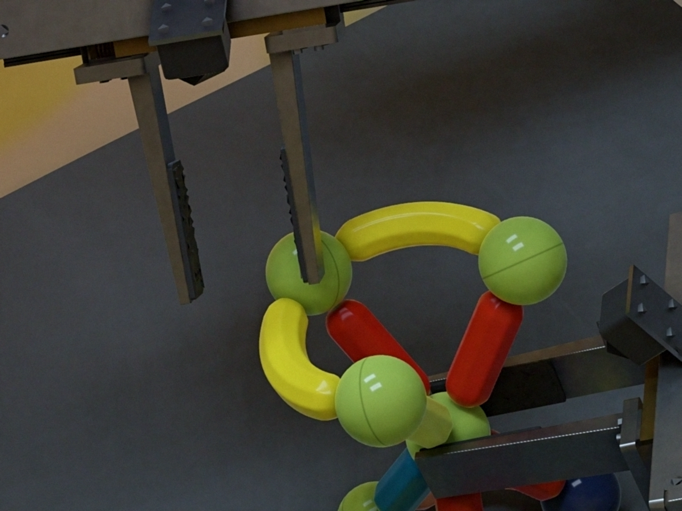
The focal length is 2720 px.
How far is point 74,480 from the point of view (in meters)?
1.249

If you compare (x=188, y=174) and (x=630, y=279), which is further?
(x=188, y=174)

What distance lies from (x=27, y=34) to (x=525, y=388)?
250 mm

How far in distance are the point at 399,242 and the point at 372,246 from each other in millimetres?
11

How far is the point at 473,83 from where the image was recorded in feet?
4.644

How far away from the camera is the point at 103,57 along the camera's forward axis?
1.025m

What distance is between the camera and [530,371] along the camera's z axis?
1.090m

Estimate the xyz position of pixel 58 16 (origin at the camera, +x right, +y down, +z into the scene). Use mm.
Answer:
(-104, -88, 1006)

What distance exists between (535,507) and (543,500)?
3.2cm

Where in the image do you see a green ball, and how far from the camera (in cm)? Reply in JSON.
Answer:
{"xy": [511, 272], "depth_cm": 103.7}

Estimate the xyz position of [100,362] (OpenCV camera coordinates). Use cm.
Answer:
(-11.5, 5.2, 130.8)

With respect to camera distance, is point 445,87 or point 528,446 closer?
point 528,446

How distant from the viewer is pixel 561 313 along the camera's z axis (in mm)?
1267

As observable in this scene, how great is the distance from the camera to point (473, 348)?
106.5 cm

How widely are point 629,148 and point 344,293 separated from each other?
31.7cm

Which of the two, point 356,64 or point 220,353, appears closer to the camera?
point 220,353

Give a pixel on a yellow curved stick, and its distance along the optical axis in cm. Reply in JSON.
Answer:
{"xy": [287, 351], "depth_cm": 104.2}

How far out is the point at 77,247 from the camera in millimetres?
1379

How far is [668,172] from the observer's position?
52.32 inches
